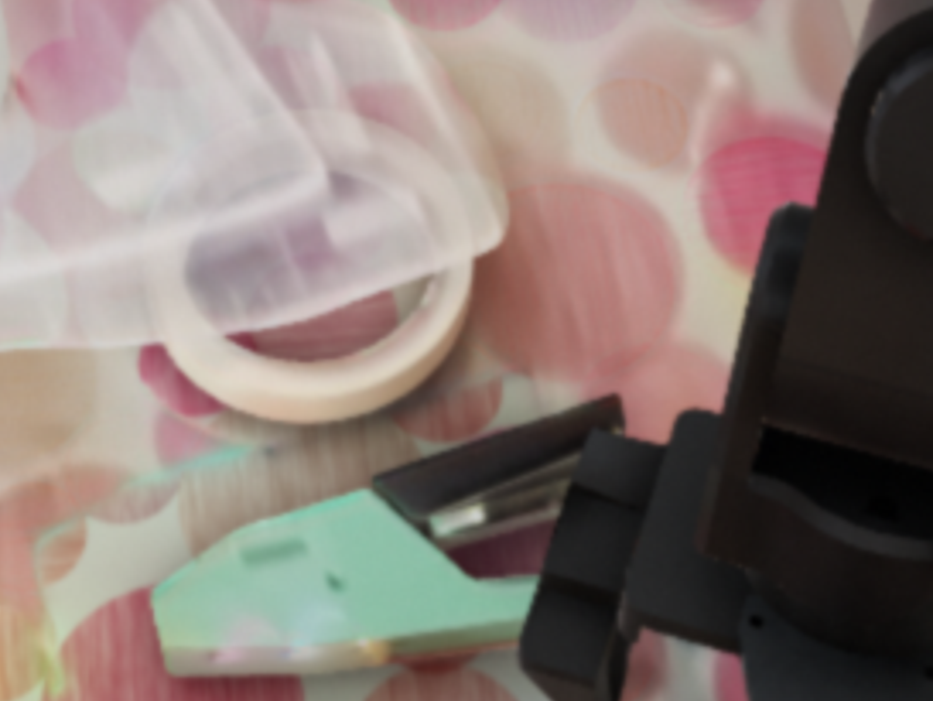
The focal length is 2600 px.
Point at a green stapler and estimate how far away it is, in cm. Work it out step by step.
Position in the image: (278, 600)
Opposite edges: (374, 475), (435, 656)
Size in the image = sqrt((435 - 374)^2 + (656 - 475)^2) = 191 px
Physical size: about 5.3 cm
Distance from the camera = focal length * physical size / size in the image = 2600 * 5.3 / 191 = 72.1 cm
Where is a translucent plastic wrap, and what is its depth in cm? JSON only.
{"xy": [227, 148], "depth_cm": 80.7}
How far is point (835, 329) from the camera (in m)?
0.54
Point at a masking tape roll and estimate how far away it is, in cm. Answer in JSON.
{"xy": [363, 394], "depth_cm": 76.5}
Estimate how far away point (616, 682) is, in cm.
68.2
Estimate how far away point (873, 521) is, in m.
0.56
